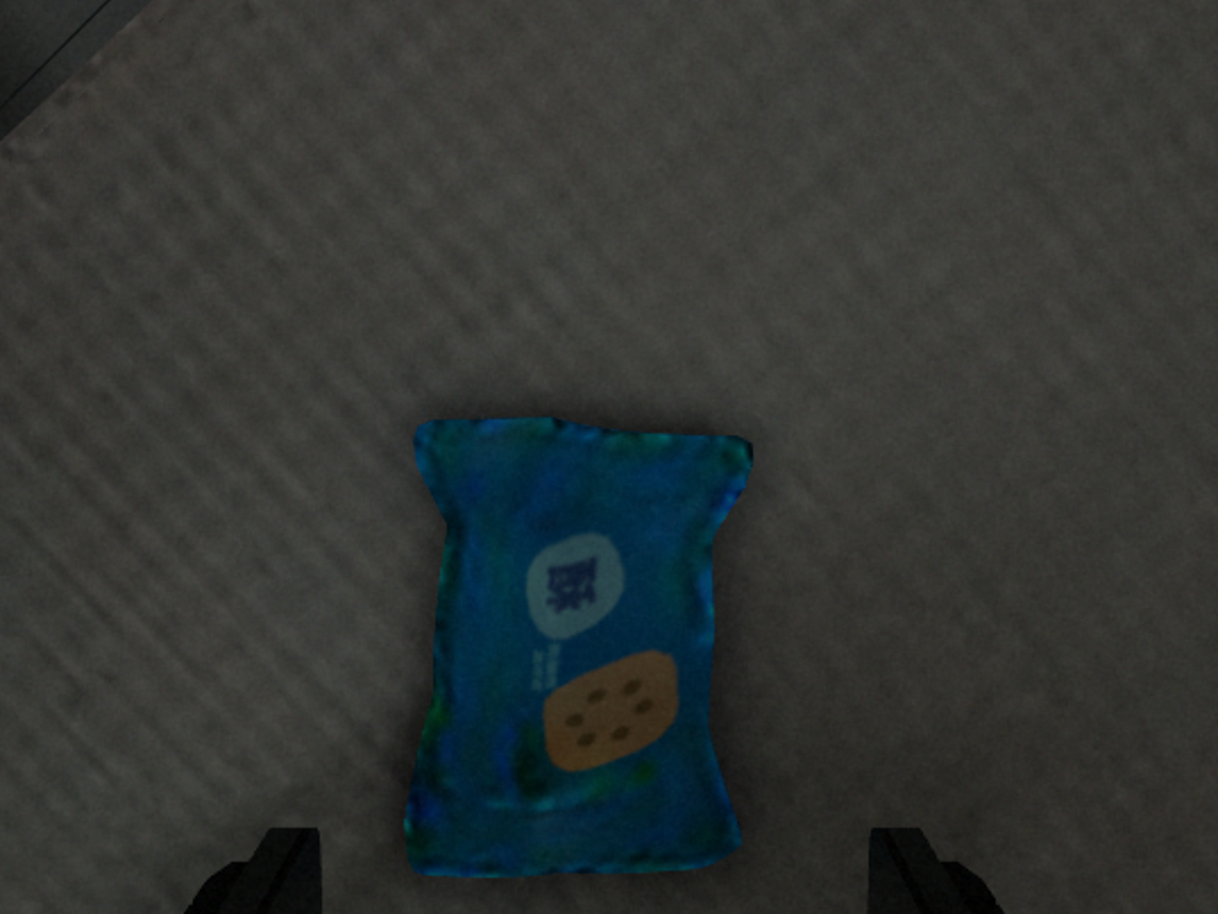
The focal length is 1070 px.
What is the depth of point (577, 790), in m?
0.230
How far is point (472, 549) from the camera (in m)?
0.234
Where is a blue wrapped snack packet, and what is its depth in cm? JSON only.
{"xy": [611, 747], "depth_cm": 23.1}
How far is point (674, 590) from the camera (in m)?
0.233
